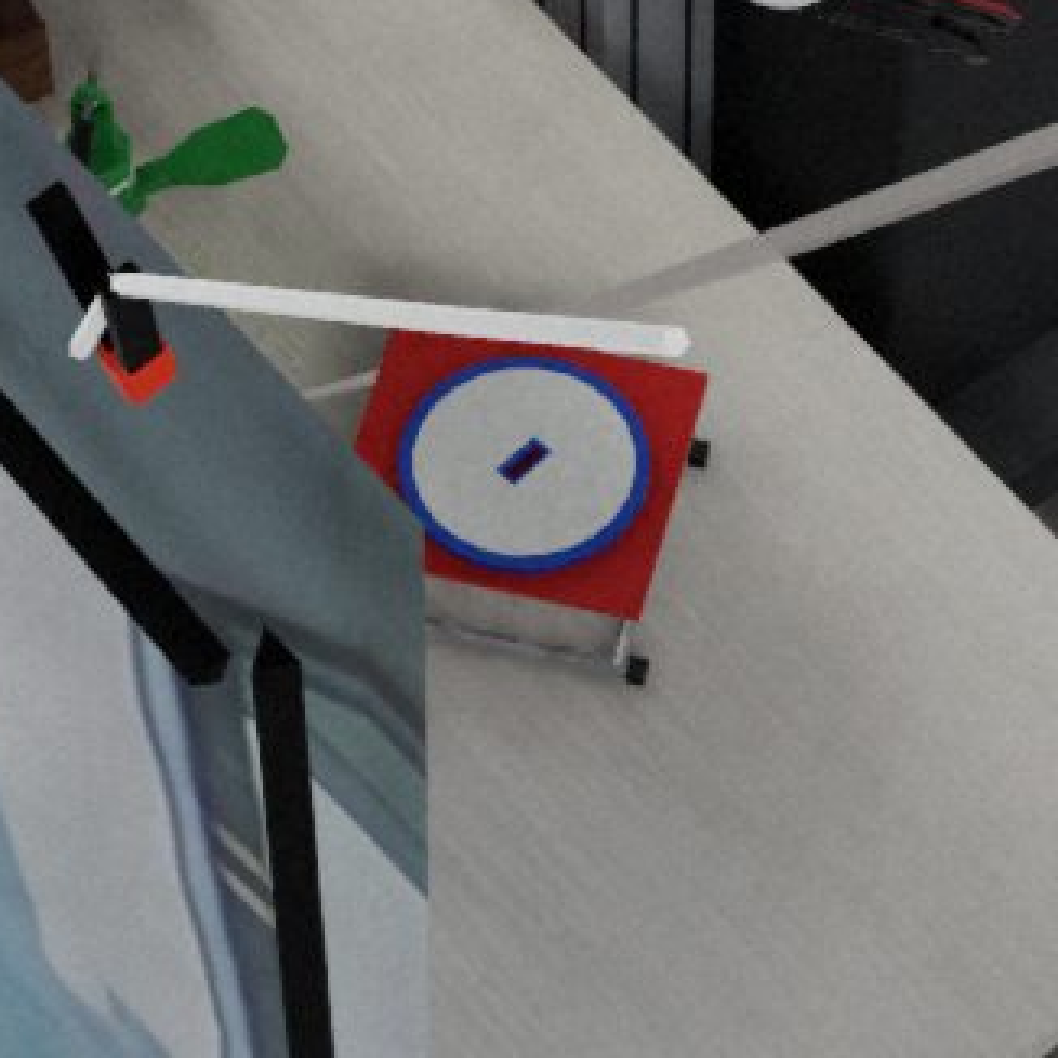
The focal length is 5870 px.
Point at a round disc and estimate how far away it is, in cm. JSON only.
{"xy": [582, 449], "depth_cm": 318.6}
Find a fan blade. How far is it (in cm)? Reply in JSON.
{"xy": [212, 147], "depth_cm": 316.7}
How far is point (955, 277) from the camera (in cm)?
386.2
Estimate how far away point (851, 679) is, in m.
3.18
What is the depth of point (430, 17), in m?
3.47
